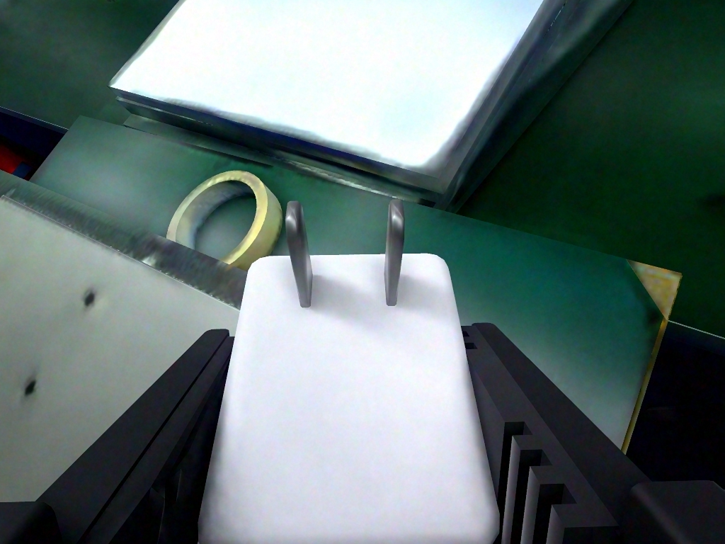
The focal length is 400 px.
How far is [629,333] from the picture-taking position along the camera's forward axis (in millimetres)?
207

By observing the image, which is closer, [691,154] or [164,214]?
[691,154]

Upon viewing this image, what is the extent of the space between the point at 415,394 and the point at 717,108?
0.412 metres

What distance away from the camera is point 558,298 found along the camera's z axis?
227 millimetres

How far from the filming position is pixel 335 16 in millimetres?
414

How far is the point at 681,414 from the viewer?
74.8 cm

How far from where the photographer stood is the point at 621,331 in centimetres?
20.9

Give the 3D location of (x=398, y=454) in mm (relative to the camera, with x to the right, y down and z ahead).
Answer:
(4, 21, 46)

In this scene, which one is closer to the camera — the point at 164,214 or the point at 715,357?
the point at 164,214

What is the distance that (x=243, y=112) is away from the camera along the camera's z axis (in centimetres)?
40.2

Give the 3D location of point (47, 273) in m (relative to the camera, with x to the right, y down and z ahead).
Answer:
(-0.199, 0.001, 0.252)

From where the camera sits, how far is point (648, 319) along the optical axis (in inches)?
8.15

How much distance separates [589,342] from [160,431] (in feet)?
0.731

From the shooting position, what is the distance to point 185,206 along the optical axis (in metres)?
0.342

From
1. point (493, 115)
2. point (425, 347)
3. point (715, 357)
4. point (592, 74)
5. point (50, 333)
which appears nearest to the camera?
point (425, 347)

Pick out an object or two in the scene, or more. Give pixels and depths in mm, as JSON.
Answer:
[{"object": "flat rectangular slab", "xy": [550, 79], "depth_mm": 371}, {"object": "cream tape roll", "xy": [207, 195], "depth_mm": 347}]

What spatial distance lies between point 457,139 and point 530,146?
4.34 inches

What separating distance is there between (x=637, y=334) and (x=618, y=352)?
0.044 ft
